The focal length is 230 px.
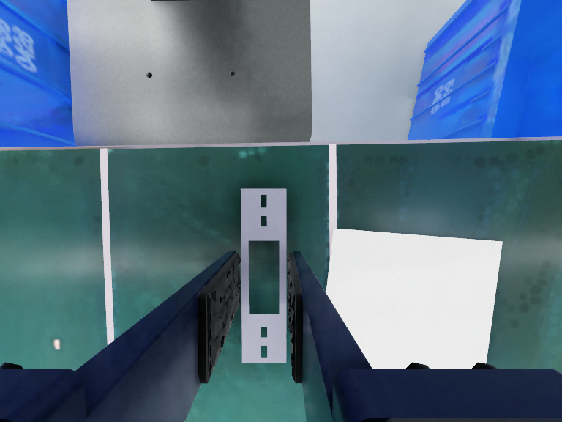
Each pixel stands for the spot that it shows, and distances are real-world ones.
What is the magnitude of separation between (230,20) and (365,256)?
1.918 feet

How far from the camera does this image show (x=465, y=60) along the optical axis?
0.623 m

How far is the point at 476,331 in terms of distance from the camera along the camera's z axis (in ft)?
0.430

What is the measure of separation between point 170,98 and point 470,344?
596 millimetres

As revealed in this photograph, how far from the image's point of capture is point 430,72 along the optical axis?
0.772 meters

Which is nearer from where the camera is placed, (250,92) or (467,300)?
(467,300)

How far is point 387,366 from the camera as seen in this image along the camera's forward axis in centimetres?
13.2

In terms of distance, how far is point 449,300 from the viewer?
5.14 inches

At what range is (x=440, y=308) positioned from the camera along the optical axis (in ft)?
0.429

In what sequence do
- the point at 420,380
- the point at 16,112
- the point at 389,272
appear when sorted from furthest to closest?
1. the point at 16,112
2. the point at 389,272
3. the point at 420,380

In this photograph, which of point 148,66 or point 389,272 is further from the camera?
point 148,66

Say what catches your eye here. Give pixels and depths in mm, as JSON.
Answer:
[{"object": "flat rectangular faceplate", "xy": [254, 332], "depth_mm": 112}]

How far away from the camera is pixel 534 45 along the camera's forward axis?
0.780 m

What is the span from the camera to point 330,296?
0.429 feet

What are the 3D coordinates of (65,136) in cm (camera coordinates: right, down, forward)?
(-53.3, -18.4, 57.7)

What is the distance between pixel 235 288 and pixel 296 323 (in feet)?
0.151

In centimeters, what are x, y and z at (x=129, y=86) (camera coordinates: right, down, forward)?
(-32.4, -26.7, 50.0)

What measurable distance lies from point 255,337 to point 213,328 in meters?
0.053
